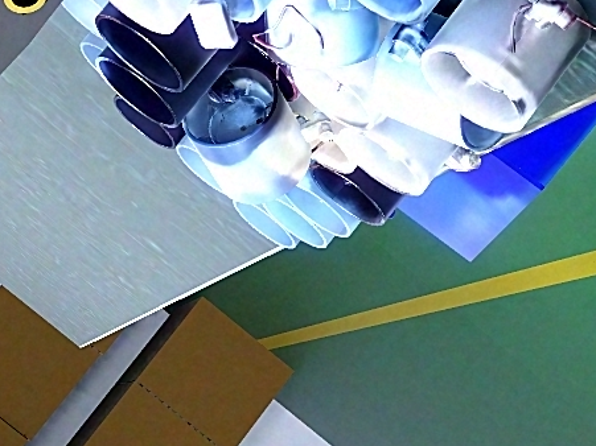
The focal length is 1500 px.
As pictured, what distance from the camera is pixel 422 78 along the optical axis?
2.351ft

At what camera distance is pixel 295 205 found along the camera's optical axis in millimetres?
987

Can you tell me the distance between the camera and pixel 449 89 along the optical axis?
0.69 metres

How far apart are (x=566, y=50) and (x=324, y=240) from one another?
37.4cm

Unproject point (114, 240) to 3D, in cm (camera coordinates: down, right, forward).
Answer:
(2.1, -21.9, 179.1)

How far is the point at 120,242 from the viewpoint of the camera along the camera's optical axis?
177.2cm

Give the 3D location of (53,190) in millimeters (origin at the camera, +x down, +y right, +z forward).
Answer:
(-38, -290, 1777)

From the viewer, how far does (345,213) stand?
0.94 m

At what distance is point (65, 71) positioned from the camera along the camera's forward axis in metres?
1.30

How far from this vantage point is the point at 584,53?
2.278 feet

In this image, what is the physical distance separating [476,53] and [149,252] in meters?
1.10

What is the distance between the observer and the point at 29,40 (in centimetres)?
21.0
